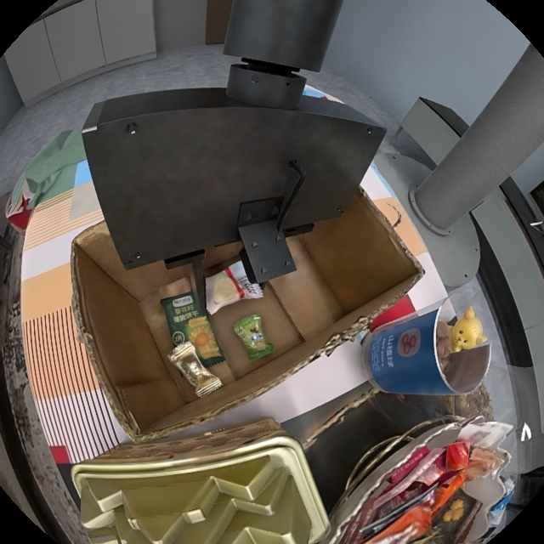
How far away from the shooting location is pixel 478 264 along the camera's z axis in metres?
0.578

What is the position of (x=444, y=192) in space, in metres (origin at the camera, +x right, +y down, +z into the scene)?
(0.453, -0.208, 0.486)

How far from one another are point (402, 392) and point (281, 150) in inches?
10.67

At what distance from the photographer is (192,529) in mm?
77

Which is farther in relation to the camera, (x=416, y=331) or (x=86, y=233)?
(x=416, y=331)

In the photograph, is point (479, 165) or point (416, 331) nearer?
point (416, 331)

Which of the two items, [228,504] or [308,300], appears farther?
[308,300]

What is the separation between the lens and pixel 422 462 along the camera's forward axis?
159mm

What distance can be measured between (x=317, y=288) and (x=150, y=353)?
8.44 inches

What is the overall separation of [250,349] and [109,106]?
0.248 meters

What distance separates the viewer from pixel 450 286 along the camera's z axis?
20.71 inches

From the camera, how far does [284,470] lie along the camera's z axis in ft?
0.445

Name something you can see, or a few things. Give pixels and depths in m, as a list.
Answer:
- gold foil candy (202, 386): 0.232 m

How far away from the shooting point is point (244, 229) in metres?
0.136

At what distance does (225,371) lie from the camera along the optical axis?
0.797 feet

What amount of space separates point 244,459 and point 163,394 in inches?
3.52

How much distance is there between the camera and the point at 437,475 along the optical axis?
145 millimetres

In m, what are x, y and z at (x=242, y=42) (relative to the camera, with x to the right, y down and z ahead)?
(-0.011, -0.090, 0.062)
